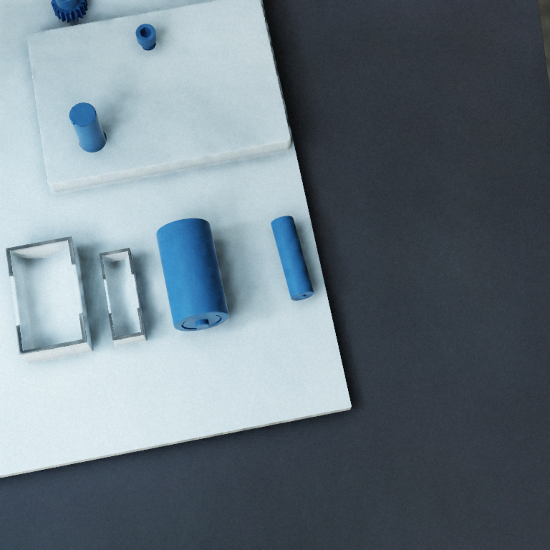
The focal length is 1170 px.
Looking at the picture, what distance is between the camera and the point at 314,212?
2.366ft

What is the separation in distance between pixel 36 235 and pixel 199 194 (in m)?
0.102

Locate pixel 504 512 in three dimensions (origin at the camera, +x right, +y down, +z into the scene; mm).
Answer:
(129, 134, 661)

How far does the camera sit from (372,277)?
0.707 metres

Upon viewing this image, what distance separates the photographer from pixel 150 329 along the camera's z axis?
692 mm

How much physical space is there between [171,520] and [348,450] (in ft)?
0.354

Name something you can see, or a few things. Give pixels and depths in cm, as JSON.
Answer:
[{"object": "blue peg", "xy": [80, 124], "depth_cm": 68.1}, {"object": "small blue cylinder", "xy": [147, 33], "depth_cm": 72.9}, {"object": "large blue cylinder", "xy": [195, 311], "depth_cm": 66.1}, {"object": "thin blue cylinder", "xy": [278, 225], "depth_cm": 69.7}]

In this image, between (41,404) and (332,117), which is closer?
(41,404)

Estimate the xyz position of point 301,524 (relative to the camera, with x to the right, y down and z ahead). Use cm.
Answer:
(1.5, 14.0, 66.1)

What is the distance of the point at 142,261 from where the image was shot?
2.316ft

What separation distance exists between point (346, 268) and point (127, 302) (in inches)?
5.23

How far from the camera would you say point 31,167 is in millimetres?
727

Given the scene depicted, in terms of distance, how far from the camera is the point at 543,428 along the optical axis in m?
0.676

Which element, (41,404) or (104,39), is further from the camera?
(104,39)

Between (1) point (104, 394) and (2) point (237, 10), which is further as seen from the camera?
(2) point (237, 10)

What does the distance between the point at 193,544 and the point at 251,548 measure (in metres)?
0.032

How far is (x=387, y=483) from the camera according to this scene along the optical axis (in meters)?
0.667

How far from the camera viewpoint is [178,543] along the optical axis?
65.8 centimetres
